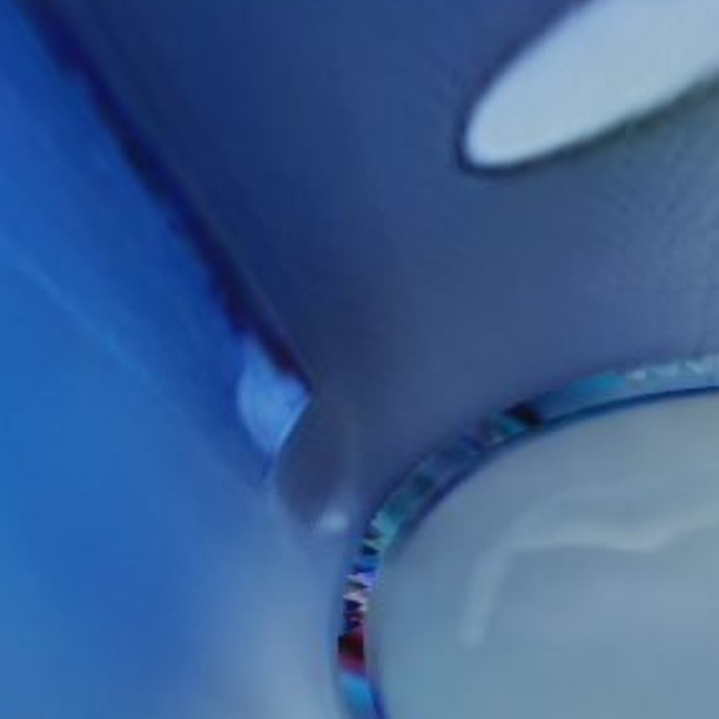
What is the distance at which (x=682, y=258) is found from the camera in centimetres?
13.8

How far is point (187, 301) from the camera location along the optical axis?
8.6cm

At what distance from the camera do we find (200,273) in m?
0.09

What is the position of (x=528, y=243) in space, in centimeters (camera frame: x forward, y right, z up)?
(13.1, 3.0, 1.9)

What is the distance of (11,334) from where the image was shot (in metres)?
0.06

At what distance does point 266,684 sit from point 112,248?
0.08 meters

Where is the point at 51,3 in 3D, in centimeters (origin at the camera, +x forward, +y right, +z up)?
(6.6, -3.8, 3.9)

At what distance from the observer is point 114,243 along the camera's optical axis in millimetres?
73

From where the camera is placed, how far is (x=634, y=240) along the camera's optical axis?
0.443 feet

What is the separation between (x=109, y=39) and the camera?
0.235 feet

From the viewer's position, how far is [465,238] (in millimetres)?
125

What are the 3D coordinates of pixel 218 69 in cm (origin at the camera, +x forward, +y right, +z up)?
(8.3, -2.3, 3.8)

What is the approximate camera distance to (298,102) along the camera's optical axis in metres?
0.09
